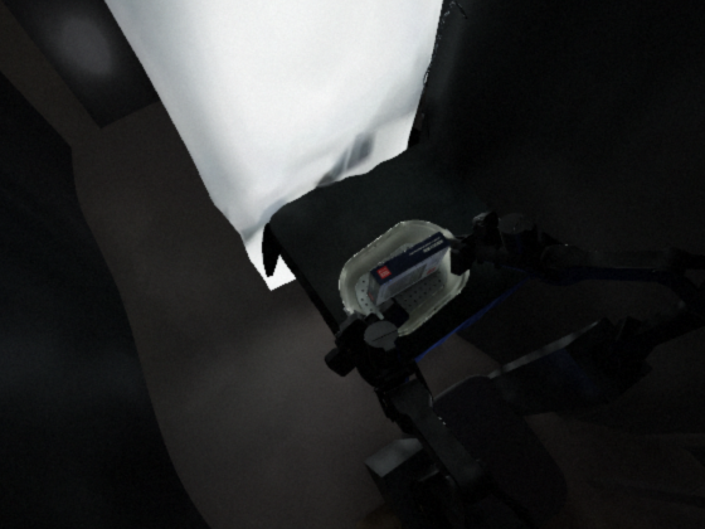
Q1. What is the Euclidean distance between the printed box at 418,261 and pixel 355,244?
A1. Best guess: 0.245 meters.

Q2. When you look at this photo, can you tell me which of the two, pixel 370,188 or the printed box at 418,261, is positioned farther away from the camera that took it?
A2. pixel 370,188

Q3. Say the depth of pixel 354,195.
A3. 1.077 meters.

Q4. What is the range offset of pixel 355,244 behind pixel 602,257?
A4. Approximately 0.320 meters.

